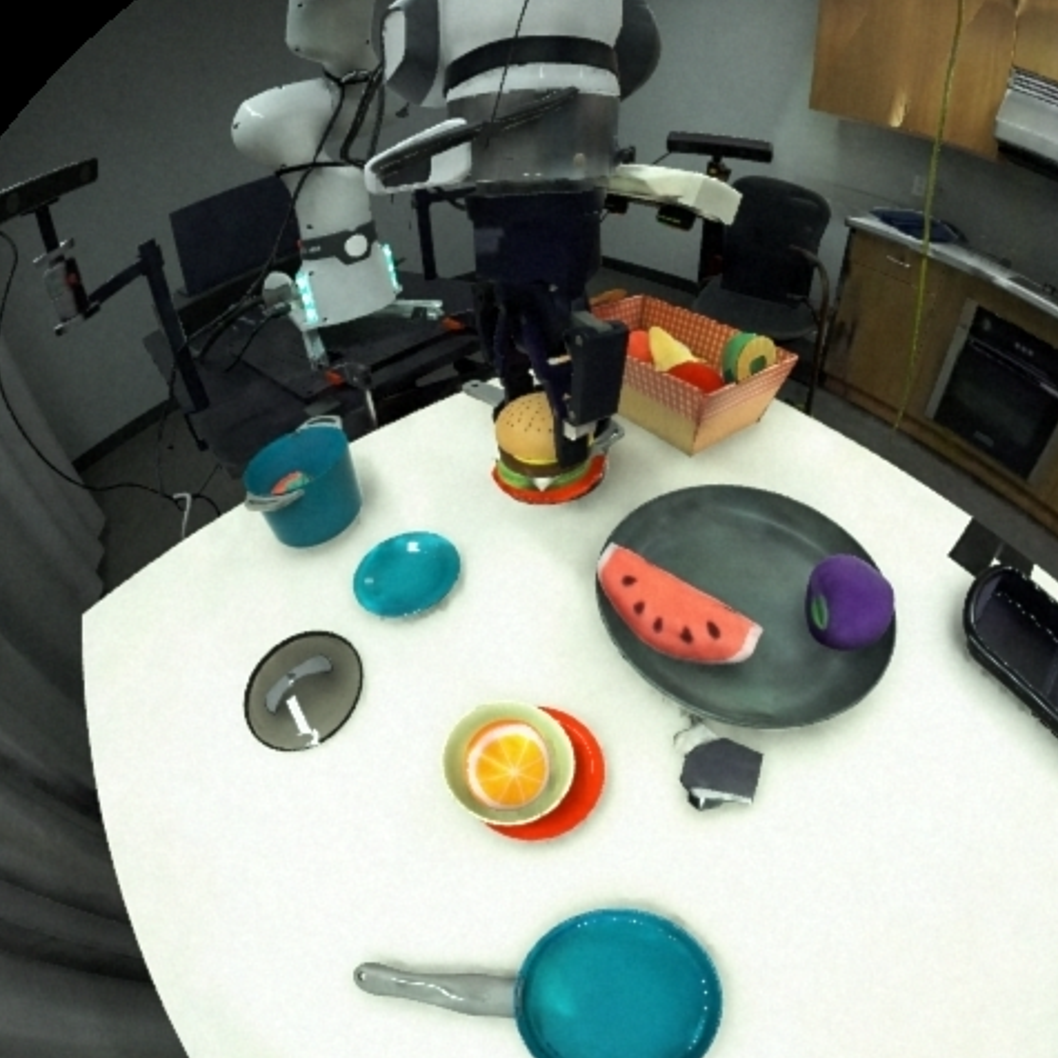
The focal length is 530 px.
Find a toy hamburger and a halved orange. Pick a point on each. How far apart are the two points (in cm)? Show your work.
Toy hamburger: at (530, 443), depth ≈ 31.4 cm
Halved orange: at (512, 756), depth ≈ 29.6 cm
Difference in the image plane ≈ 18.9 cm
Depth difference = 31.4 - 29.6 = 1.8 cm
Straight-line distance = sqrt(difference in the image plane^2 + depth difference^2) = sqrt(18.9^2 + 1.8^2) = 19.0 cm
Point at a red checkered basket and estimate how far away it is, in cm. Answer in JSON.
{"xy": [690, 425], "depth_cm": 52.6}
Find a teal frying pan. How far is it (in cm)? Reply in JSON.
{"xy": [587, 1012], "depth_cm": 24.0}
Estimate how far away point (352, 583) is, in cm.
44.4
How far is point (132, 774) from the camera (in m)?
0.30
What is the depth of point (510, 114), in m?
0.14
